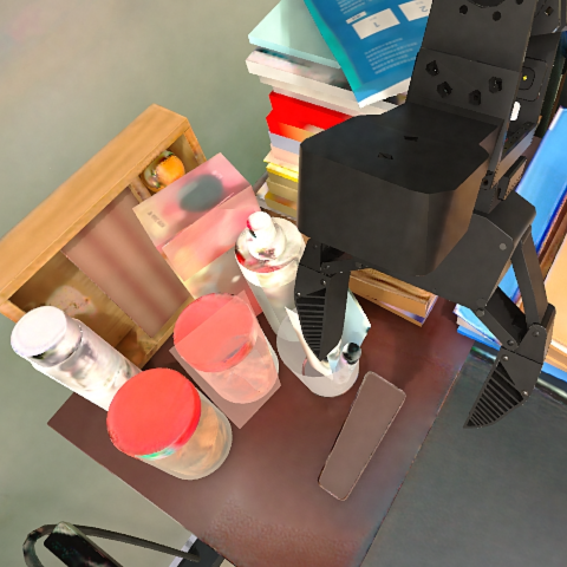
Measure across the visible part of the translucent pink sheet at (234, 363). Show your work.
Actual size ≈ 6.6 cm
Endpoints: (203, 390), (265, 339)
Size in pixels = √((265 - 203)² + (390 - 339)²) = 80 px
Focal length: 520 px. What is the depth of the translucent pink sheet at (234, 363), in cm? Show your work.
Distance = focal length · actual size / size in pixels = 520 · 6.6 / 80 = 42.9 cm
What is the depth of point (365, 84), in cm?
35.8
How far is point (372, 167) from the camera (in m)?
0.143
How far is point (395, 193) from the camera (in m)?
0.138
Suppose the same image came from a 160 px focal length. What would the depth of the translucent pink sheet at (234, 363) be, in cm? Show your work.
Distance = focal length · actual size / size in pixels = 160 · 6.6 / 80 = 13.2 cm
